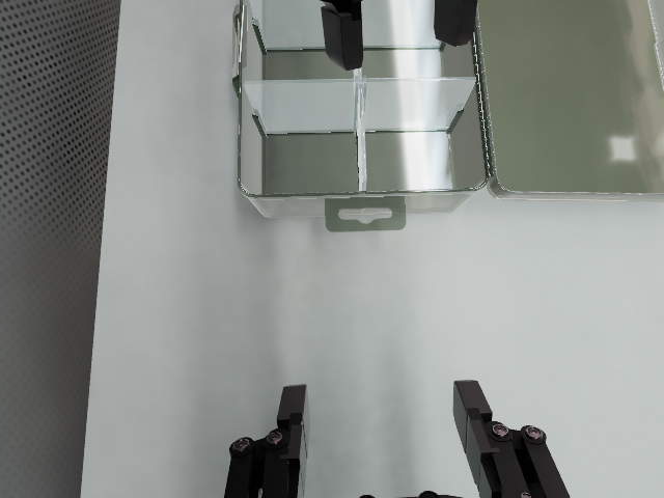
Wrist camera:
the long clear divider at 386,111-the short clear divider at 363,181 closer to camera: the short clear divider
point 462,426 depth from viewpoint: 164 mm
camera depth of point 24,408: 256 mm
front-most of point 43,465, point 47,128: point 43,465
